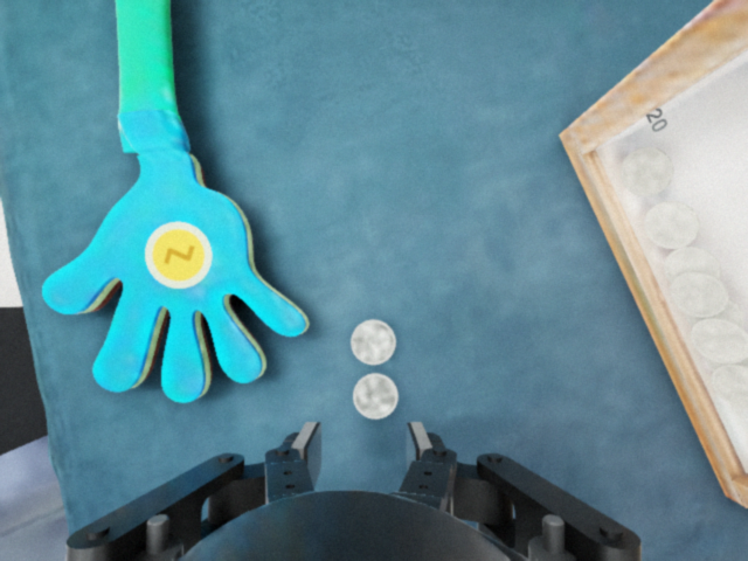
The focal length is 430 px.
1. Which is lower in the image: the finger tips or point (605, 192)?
the finger tips
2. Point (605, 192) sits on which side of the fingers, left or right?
right
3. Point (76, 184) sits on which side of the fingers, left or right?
left
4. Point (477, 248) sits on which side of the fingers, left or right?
right
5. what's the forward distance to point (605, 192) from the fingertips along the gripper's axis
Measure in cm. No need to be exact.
3
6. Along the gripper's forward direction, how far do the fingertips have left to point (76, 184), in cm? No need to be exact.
5
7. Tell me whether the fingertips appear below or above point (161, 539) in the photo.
above
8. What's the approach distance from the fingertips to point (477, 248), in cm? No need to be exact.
4
